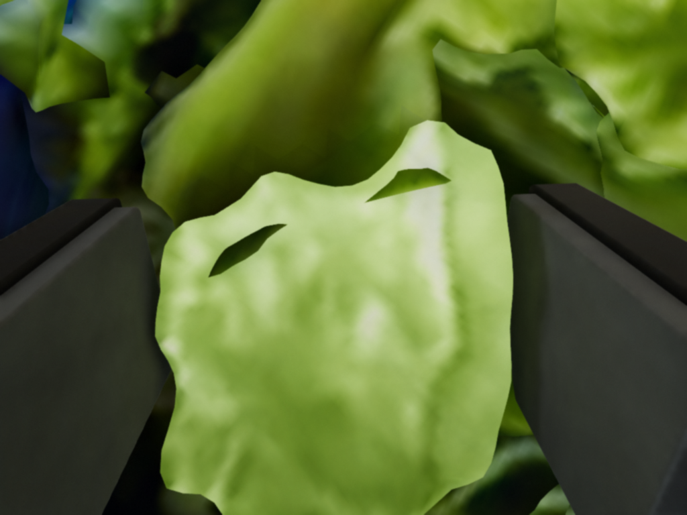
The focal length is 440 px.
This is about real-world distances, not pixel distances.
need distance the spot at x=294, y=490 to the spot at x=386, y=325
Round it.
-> 1 in
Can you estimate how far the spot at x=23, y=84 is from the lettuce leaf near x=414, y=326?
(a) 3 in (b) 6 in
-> a
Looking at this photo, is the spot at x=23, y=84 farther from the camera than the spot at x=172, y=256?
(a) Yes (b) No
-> a
